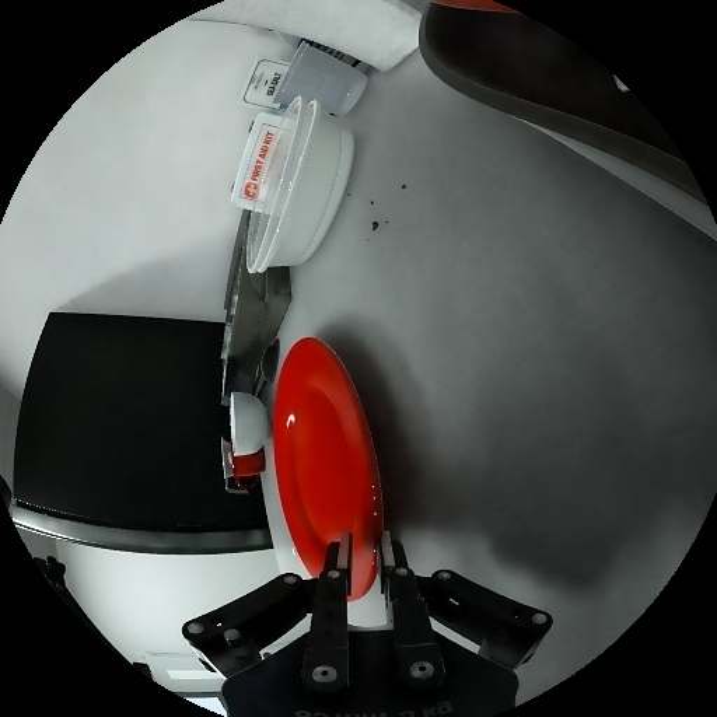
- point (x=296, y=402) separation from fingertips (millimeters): 190
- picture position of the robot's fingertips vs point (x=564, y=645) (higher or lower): higher
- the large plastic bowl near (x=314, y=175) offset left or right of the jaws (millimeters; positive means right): -48
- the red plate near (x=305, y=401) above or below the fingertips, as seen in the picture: above
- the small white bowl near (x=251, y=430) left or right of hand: left
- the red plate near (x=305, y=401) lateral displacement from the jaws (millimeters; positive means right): -61
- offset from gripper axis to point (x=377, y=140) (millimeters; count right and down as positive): (+15, -333)
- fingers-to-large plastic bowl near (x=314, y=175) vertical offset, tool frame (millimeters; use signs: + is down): -300
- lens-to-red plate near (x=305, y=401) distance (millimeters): 278
